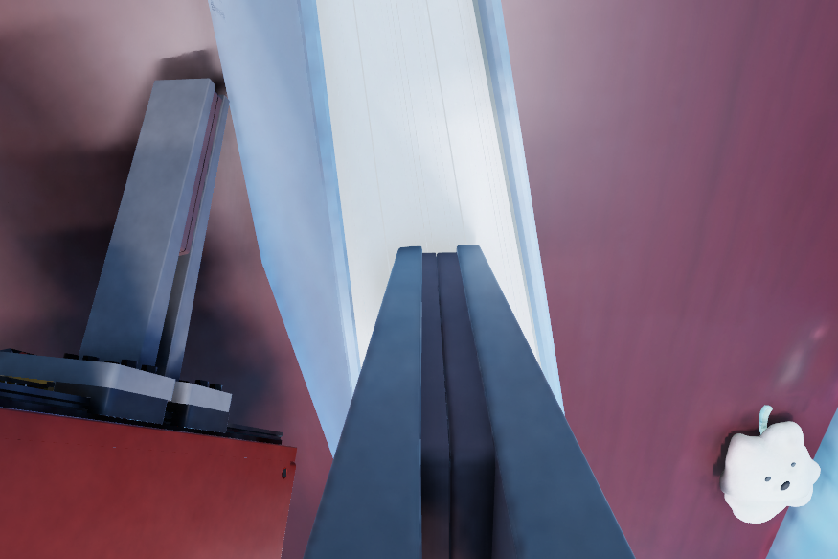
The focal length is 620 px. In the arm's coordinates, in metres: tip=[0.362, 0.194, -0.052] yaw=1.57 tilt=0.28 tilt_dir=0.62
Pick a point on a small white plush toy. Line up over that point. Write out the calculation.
Small white plush toy: at (749, 490)
Where the gripper would land: (434, 299)
Error right in the picture ~ 0.208 m
Error up in the picture ~ -0.236 m
Picture right, in the arm's axes = (cos(yaw), sin(yaw)) = (cos(1.57), sin(1.57)) = (0.001, 1.000)
Picture up, in the arm's axes = (-sin(yaw), cos(yaw)) = (-1.000, 0.001)
Move = error right * picture right + error up * picture up = 0.208 * (0.001, 1.000) + (-0.236) * (-1.000, 0.001) = (0.236, 0.208) m
Goal = tip + move = (0.362, 0.194) + (0.236, 0.208) = (0.598, 0.402) m
Distance to move = sqrt(0.236**2 + 0.208**2) = 0.315 m
Lined up to begin with (within 0.02 m)? 0.315 >= 0.02, so no
